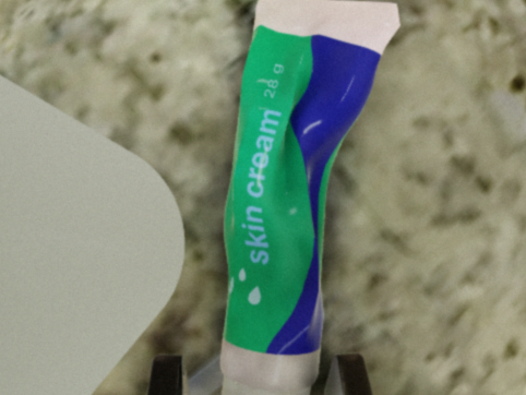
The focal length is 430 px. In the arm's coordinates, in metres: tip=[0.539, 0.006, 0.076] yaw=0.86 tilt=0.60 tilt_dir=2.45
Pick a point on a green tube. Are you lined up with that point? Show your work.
Green tube: at (298, 108)
Going straight down, the gripper lands at: (256, 353)
Offset right in the image ≈ 0.010 m
Offset up in the image ≈ 0.065 m
Image right, in the arm's axes = (cos(yaw), sin(yaw)) = (cos(0.86), sin(0.86)) = (0.652, 0.758)
Image up, in the arm's axes = (-sin(yaw), cos(yaw)) = (-0.758, 0.652)
Move = offset right × image right + offset up × image up = 0.010 × (0.652, 0.758) + 0.065 × (-0.758, 0.652) = (-0.043, 0.050) m
Goal = tip + move = (0.539, 0.006) + (-0.043, 0.050) = (0.496, 0.056) m
Length of the move = √((-0.043)² + 0.050²) = 0.066 m
Lined up (within 0.02 m)? 0.066 ≥ 0.02, so no
